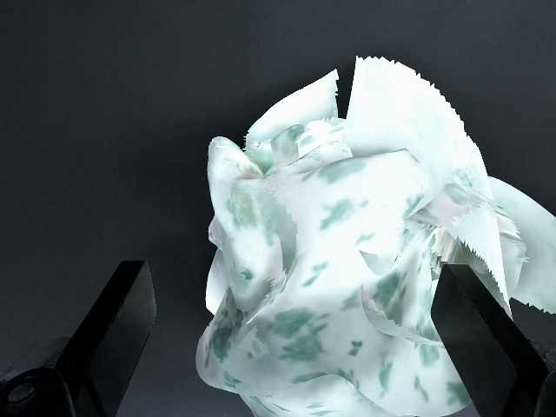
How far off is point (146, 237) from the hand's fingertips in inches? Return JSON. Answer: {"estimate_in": 3.7}
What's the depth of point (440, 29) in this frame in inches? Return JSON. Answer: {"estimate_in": 4.5}
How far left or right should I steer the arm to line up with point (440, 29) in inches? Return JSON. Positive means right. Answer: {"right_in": 1.9}
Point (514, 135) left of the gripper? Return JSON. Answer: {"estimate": false}
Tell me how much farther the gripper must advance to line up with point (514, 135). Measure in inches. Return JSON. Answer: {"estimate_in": 1.0}
